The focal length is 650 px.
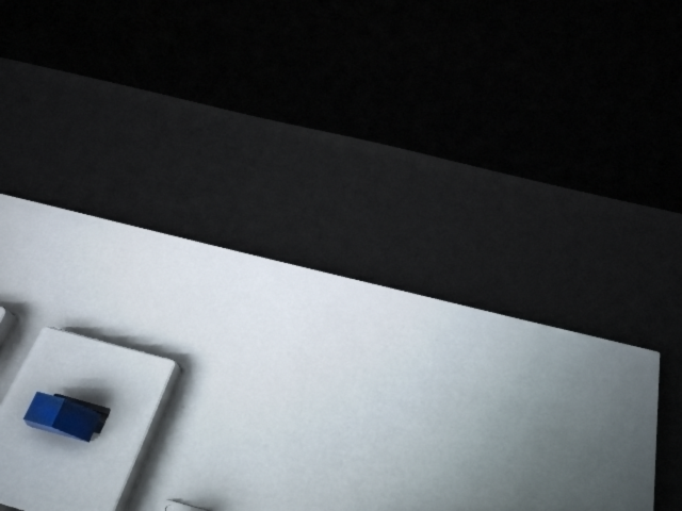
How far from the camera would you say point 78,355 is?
22.1cm

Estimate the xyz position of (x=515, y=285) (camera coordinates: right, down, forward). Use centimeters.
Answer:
(6.7, 1.2, 25.0)

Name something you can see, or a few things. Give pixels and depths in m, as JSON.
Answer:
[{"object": "small blue block", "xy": [55, 409], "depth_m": 0.195}]

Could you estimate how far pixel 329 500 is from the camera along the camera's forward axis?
0.206 meters

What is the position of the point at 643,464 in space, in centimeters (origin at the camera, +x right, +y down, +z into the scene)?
(9.8, 6.8, 21.1)

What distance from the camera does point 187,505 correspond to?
0.670 feet

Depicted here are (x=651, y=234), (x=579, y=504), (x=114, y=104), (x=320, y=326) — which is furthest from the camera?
(x=114, y=104)

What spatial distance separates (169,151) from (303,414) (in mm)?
133

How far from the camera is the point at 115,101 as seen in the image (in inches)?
11.70

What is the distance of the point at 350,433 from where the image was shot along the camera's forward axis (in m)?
0.217

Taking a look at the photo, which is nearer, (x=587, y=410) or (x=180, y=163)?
(x=587, y=410)

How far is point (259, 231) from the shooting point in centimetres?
26.3

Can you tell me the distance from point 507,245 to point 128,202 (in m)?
0.156

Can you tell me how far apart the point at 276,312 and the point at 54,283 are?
0.279ft

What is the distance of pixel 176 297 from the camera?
0.792 ft

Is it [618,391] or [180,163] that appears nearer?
[618,391]

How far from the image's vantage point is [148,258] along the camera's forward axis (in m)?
0.250

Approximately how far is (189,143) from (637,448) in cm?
21.2
